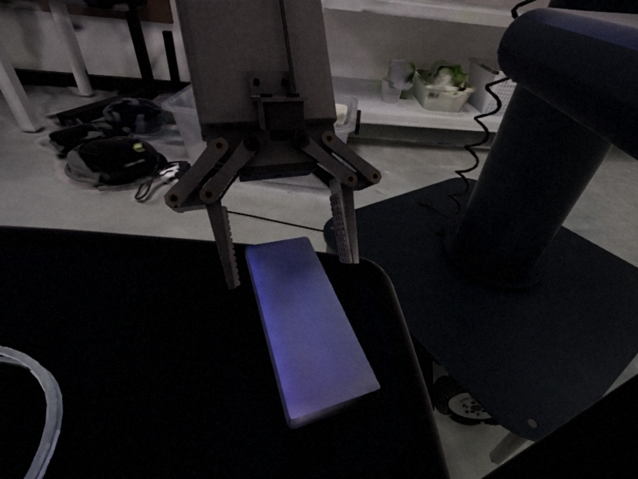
Query: How far off is the spot at 16,464 from the black bag at 86,159?
Result: 124.8 cm
Query: Taking depth into account, what's the distance between the blue flat box at 327,355 and the white coiled cable at 32,364?
Result: 17.1 cm
Query: Give me the range from the camera to the black bag at 86,159.
Result: 117.8 cm
Query: What depth would a depth sensor at the camera report for the white coiled cable at 32,364?
Result: 20.3 cm
Query: How far is the blue flat box at 327,355 from me, looking through this camera?
Result: 21.0 cm
